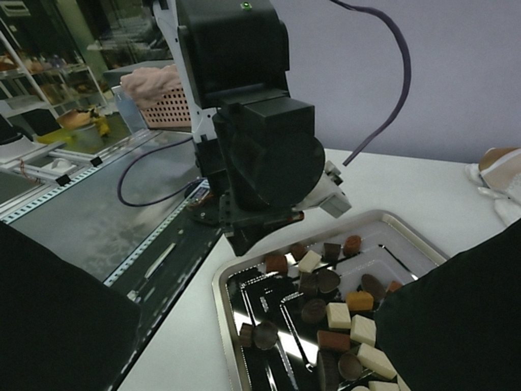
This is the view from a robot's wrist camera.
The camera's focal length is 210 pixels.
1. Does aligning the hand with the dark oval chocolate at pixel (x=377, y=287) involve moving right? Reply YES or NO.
YES.
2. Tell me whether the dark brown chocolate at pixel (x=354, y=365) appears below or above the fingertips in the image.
Below.
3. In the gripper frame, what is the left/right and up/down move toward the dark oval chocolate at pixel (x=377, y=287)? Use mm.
Right by 161 mm, then down by 89 mm.
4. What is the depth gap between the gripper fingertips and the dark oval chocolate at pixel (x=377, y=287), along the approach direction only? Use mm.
215 mm.
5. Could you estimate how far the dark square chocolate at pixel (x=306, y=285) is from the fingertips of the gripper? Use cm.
25.3 cm.
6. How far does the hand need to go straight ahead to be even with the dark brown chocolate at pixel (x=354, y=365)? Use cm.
15.5 cm.
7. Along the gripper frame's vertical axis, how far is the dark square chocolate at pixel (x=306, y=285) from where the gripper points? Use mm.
Down by 91 mm.
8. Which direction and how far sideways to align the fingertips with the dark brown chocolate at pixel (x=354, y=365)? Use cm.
Right by 10.3 cm.
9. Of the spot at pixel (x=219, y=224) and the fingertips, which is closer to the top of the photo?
The spot at pixel (x=219, y=224).
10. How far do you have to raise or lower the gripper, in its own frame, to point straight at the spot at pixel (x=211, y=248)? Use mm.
Down by 62 mm.
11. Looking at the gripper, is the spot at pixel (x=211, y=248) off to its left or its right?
Left.
